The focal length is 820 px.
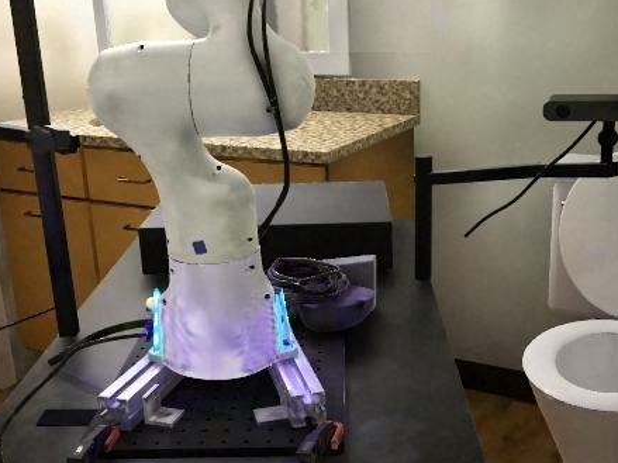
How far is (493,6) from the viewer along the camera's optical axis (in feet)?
7.272

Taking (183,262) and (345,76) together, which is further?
(345,76)

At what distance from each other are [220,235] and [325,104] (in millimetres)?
1658

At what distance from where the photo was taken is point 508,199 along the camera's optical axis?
7.686 ft

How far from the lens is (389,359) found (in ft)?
3.717

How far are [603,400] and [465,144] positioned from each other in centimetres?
93.9

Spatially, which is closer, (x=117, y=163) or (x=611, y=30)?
(x=611, y=30)

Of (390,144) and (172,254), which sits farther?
(390,144)

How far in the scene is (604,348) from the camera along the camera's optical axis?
2006 millimetres

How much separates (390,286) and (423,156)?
22.8 cm

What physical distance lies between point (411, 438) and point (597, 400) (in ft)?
2.834

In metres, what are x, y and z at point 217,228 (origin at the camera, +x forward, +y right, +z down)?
(0.928, -0.103, -0.003)

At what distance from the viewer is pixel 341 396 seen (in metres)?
1.012

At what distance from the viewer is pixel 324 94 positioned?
8.291 ft

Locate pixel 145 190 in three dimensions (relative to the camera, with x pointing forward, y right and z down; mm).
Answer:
(2290, -454, -114)

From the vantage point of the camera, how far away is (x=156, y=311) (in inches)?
39.52

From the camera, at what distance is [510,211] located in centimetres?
235.1

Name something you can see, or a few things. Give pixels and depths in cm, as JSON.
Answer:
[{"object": "black clamp", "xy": [311, 448], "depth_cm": 83.7}, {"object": "coiled cable", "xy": [296, 268], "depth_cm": 126.4}]
